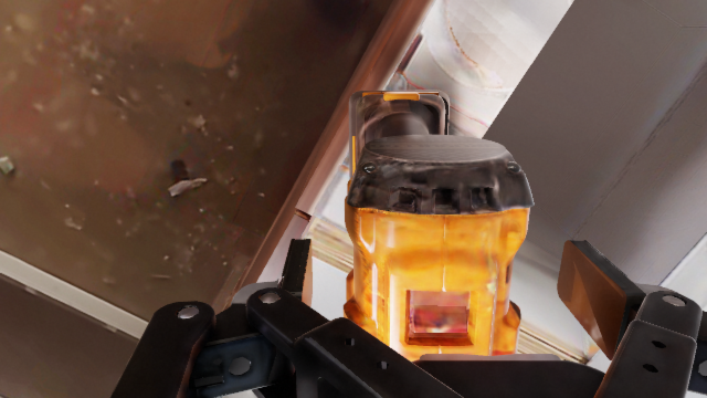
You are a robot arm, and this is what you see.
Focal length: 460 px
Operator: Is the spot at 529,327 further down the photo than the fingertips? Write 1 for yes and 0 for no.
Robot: 1.
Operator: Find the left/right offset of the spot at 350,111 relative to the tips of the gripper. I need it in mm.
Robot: My estimate is 30 millimetres to the left.
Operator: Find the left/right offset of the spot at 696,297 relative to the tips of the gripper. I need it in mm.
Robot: My estimate is 222 millimetres to the right.
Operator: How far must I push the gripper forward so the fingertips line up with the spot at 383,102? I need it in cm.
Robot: Approximately 15.3 centimetres.
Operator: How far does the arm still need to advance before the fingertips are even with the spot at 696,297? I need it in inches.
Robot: 5.3 inches or so.
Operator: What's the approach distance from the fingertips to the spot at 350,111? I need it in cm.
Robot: 17.4 centimetres ahead.
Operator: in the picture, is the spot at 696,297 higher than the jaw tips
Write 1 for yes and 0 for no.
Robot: 0.
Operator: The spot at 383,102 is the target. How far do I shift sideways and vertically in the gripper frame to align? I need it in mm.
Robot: The gripper should go 8 millimetres to the left and 35 millimetres up.
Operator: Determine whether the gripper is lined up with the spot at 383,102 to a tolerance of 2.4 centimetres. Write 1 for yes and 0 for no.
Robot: 0
